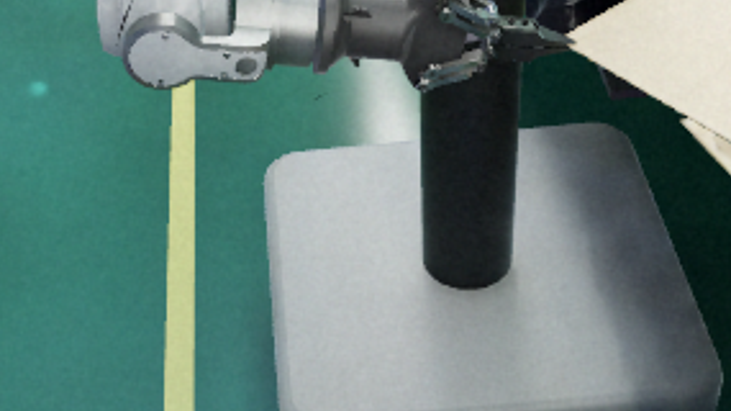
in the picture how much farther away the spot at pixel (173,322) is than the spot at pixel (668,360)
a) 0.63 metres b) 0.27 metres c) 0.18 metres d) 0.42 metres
d
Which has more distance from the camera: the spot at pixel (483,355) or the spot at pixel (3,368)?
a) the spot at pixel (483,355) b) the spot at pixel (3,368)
b
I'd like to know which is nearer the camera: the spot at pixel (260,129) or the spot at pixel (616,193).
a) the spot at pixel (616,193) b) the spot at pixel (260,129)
a
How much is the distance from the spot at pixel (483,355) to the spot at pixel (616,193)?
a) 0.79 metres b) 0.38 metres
b
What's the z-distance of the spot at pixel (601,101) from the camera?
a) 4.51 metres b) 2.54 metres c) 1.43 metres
b
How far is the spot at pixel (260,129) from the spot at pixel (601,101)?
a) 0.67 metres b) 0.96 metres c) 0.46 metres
a
